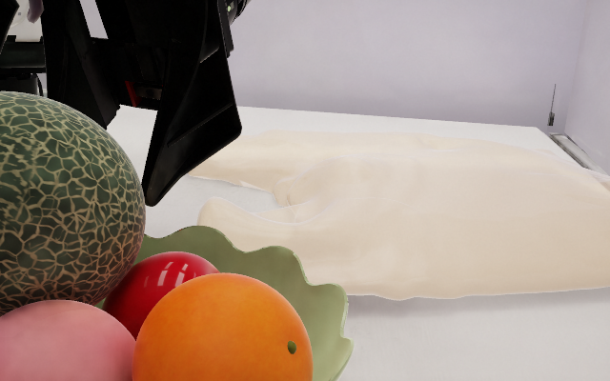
**What is the distance between the camera and point 166,239? Answer in centimeters.**
42.6 centimeters

**How far back from the lens is point 172,216? Answer in centimeters.**
64.1 centimeters

**Given 50 centimeters, is point 135,162 nearer the camera than that?**
No

**What is the distance between the camera and point 212,30? Answer in centimeters.**
38.4 centimeters

